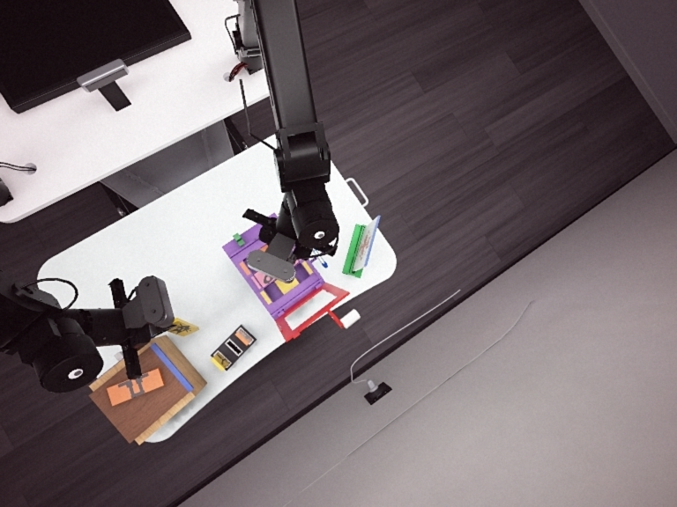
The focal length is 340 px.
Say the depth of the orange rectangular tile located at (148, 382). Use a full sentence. The distance from the camera to the orange rectangular tile located at (148, 382) is 0.642m.
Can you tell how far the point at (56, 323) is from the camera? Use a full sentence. In camera coordinates, the point at (56, 323) has a depth of 0.444m.
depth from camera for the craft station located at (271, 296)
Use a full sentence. The camera is separated from the craft station located at (271, 296) by 0.735m.
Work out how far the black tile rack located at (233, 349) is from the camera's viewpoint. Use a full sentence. The black tile rack located at (233, 349) has a depth from the camera of 0.767m.
